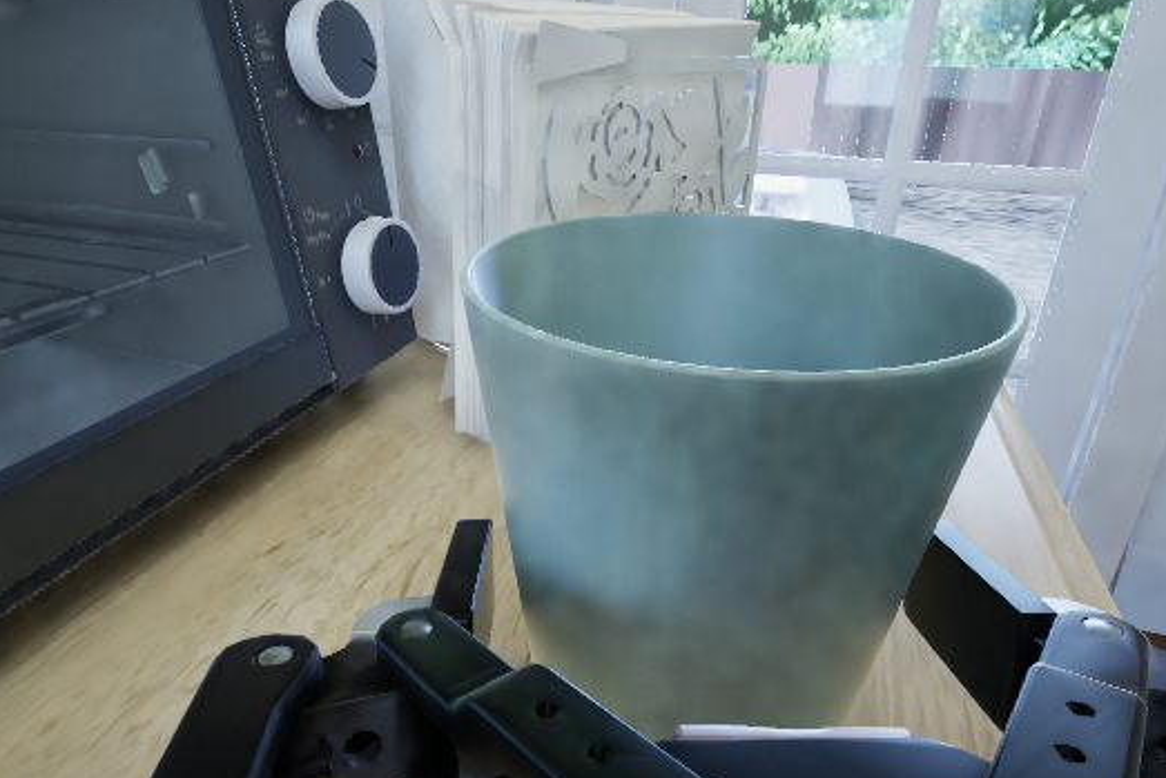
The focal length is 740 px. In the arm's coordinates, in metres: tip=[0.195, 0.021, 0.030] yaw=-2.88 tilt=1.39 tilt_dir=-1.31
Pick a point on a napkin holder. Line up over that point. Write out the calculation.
Napkin holder: pixel (558, 179)
Going straight down, the gripper lands at: (670, 722)
Error right in the picture ≈ -0.029 m
Error up in the picture ≈ 0.143 m
Picture right, in the arm's axes = (cos(yaw), sin(yaw)) = (cos(-2.88), sin(-2.88)) = (-0.966, -0.259)
Picture up, in the arm's axes = (-sin(yaw), cos(yaw)) = (0.259, -0.966)
Move = error right · picture right + error up · picture up = -0.029 · (-0.966, -0.259) + 0.143 · (0.259, -0.966) = (0.065, -0.131) m
Target = tip + move = (0.195, 0.021) + (0.065, -0.131) = (0.260, -0.110) m
Length of the move = √(0.065² + (-0.131)²) = 0.146 m
Already lined up (within 0.02 m)? 0.146 ≥ 0.02, so no
